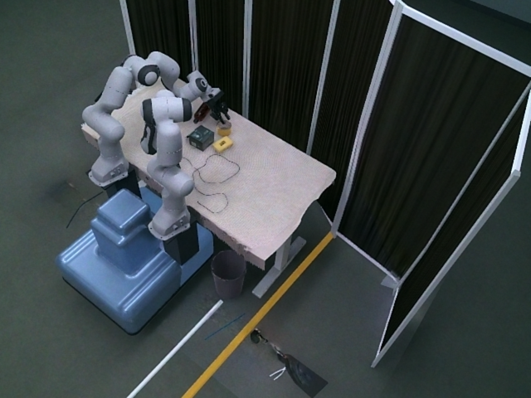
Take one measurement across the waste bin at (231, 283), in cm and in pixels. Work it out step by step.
Real size ≈ 20.4 cm
Opposite edges: (211, 270), (243, 278)
Apparent size = √((243 - 211)² + (278 - 270)²) = 33 px
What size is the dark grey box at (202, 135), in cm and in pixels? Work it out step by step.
Real size ≈ 13.7 cm
Opposite edges: (193, 145), (209, 129)
Apparent size = √((209 - 193)² + (145 - 129)²) = 23 px
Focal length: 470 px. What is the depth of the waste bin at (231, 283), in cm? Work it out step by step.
Depth = focal length × real size / apparent size = 470 × 20.4 / 33 = 290.5 cm
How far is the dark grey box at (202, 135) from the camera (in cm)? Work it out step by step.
Depth = focal length × real size / apparent size = 470 × 13.7 / 23 = 280.0 cm
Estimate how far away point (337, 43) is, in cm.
248.8
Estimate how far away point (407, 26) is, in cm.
194.7
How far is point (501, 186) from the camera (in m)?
1.49
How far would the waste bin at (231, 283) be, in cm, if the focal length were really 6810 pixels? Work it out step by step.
Depth = focal length × real size / apparent size = 6810 × 20.4 / 33 = 4209.8 cm
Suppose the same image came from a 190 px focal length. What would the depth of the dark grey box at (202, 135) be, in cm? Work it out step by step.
Depth = focal length × real size / apparent size = 190 × 13.7 / 23 = 113.2 cm
